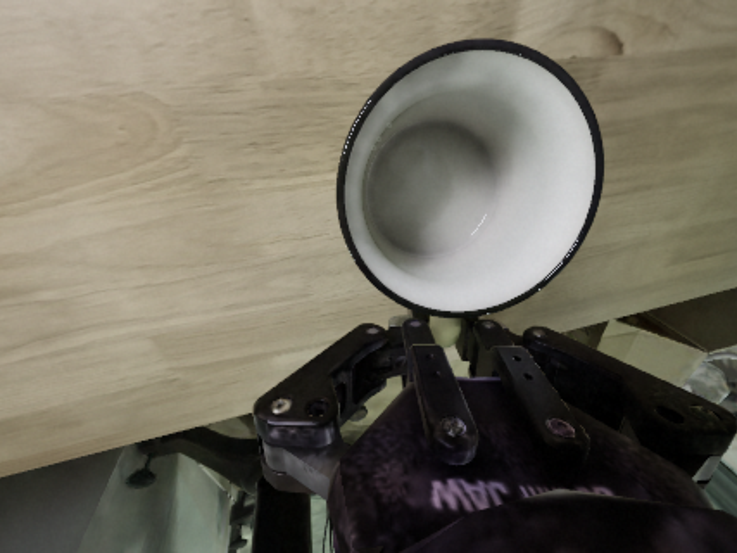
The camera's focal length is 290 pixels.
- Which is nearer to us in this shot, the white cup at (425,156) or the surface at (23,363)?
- From the camera's viewpoint, the closer of the white cup at (425,156) and the surface at (23,363) is the white cup at (425,156).
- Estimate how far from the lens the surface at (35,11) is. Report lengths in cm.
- In camera coordinates, the surface at (35,11) has a depth of 12.7 cm.
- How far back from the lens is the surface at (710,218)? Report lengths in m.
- Along the camera's viewing axis, the surface at (710,218) is 0.294 m out.
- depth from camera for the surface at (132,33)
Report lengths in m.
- The distance from the camera to the surface at (132,33) is 0.136 m.
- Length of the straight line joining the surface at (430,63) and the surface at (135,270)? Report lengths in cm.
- The distance separating the surface at (430,63) and the surface at (135,270) is roughly 21.1 cm.
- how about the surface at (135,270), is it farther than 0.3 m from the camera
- no
